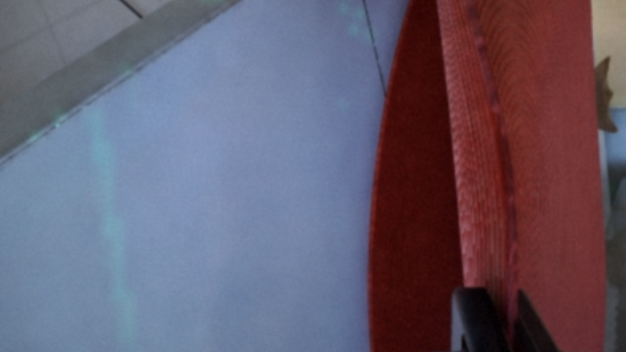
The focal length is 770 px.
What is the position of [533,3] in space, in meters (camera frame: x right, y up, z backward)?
(0.100, 0.078, -0.345)

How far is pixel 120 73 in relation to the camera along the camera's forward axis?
209mm

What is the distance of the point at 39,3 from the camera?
1067 millimetres

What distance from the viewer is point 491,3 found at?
11.08 inches

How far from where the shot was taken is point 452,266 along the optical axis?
0.416m

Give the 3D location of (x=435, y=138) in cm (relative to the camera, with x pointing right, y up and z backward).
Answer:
(6.2, 1.9, -39.0)

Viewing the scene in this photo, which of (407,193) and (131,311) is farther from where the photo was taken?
(407,193)

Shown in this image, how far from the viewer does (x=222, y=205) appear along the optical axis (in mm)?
246

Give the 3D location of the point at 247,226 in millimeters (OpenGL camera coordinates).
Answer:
(-22, -17, -258)

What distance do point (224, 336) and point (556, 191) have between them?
0.198 metres

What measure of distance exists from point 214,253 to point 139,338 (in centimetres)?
3.8

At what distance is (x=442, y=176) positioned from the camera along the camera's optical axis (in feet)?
1.311

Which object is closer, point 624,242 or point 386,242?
point 386,242

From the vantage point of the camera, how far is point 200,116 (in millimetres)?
235

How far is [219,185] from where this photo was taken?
24.4 centimetres

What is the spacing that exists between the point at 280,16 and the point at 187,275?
0.097 meters

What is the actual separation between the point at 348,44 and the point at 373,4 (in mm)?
30

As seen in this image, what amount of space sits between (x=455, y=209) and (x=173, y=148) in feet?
0.747

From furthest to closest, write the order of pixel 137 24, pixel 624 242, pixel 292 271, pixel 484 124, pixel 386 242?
pixel 624 242, pixel 386 242, pixel 292 271, pixel 137 24, pixel 484 124

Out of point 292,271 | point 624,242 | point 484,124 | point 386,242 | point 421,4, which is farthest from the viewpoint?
point 624,242

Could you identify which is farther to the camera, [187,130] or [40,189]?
[187,130]

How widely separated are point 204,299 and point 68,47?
3.132 ft

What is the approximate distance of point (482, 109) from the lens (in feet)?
0.507
